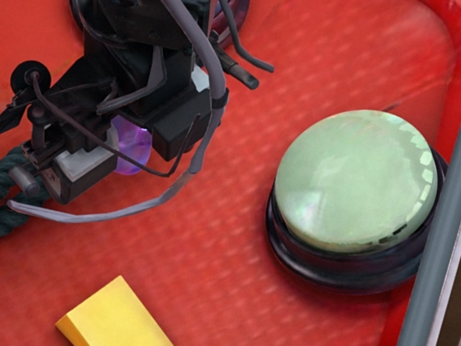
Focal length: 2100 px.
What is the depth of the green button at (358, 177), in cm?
96.1
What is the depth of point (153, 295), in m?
0.952
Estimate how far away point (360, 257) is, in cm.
92.5
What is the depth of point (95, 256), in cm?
96.0
